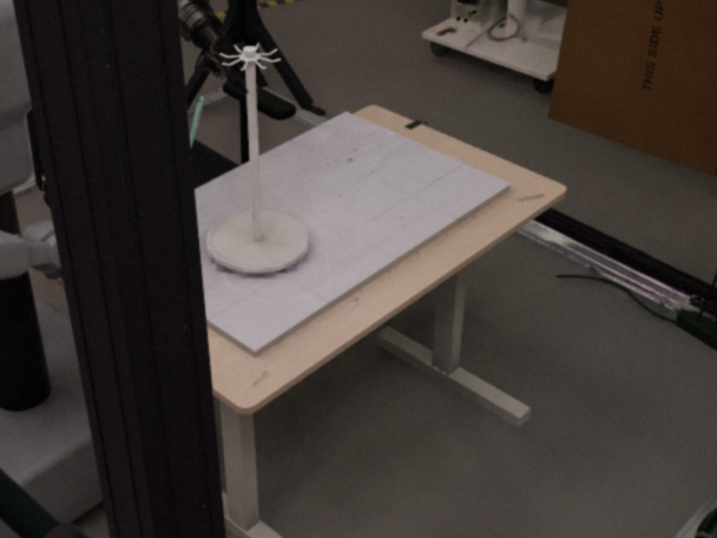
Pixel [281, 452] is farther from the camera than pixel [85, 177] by 6.3 feet.
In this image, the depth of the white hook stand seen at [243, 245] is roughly 7.3 feet.
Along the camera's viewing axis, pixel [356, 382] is 9.4 feet out.
